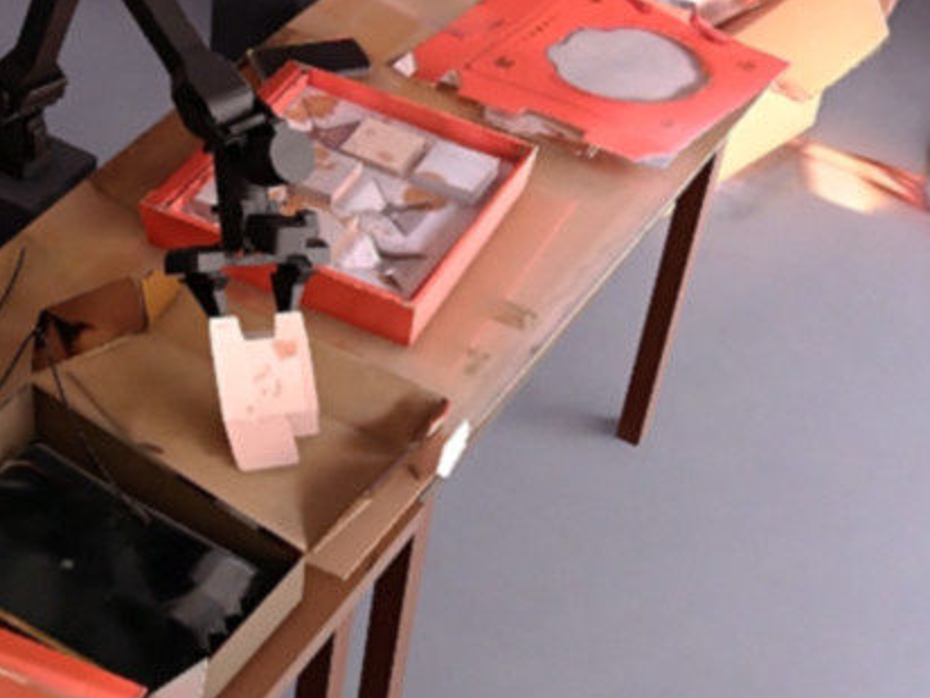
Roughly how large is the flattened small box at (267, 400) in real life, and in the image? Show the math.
Real size: about 15.3 cm
Edges: (257, 331), (278, 465)
Size in the image = sqrt((278 - 257)^2 + (465 - 331)^2) = 136 px
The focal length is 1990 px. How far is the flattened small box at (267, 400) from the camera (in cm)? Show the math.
Depth = focal length * real size / size in the image = 1990 * 15.3 / 136 = 223.9 cm
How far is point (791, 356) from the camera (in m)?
3.560
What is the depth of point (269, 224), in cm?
209.4
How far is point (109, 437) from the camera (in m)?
2.065
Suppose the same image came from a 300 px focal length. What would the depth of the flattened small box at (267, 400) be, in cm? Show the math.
Depth = focal length * real size / size in the image = 300 * 15.3 / 136 = 33.8 cm
